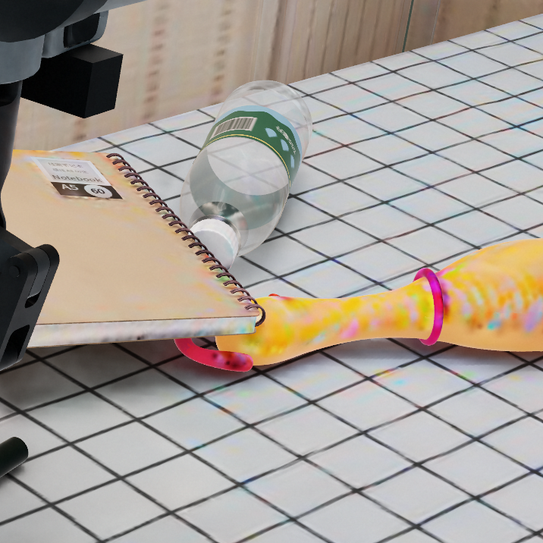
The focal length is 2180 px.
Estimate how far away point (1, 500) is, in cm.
106.6
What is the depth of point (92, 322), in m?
1.137
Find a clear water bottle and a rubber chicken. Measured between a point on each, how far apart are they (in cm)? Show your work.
Clear water bottle: at (235, 162), depth ≈ 130.3 cm
Rubber chicken: at (506, 308), depth ≈ 121.7 cm
Difference across the image ≈ 17.0 cm
Depth difference = 130.3 − 121.7 = 8.6 cm
Straight-line distance = √(difference across the image² + depth difference²) = √(17.0² + 8.6²) = 19.1 cm
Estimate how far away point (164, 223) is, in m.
1.255
